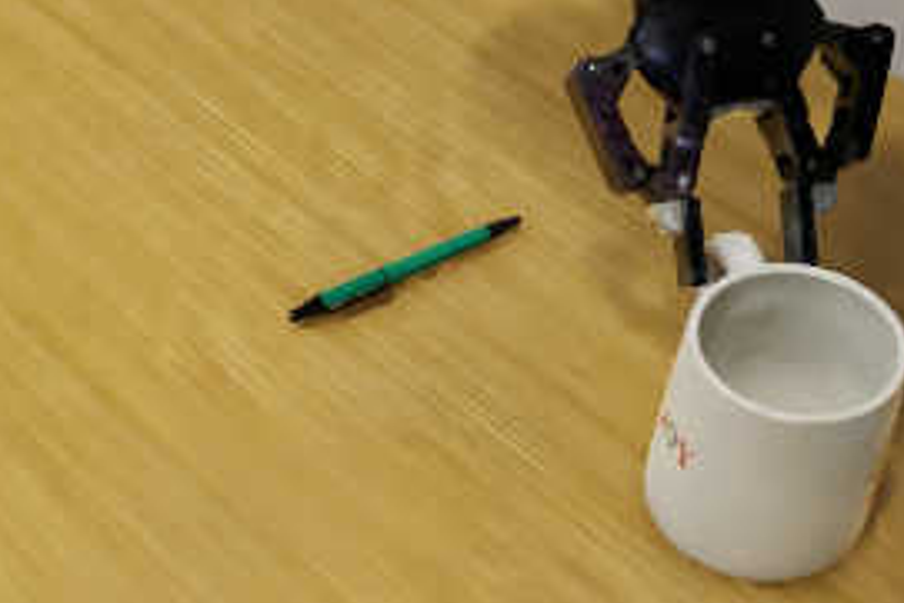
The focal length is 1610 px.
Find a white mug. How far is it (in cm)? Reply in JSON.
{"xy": [765, 351], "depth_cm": 72.1}
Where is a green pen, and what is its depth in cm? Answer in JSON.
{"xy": [355, 288], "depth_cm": 81.4}
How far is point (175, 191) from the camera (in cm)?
88.2
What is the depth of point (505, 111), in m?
0.914
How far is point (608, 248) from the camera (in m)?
0.840
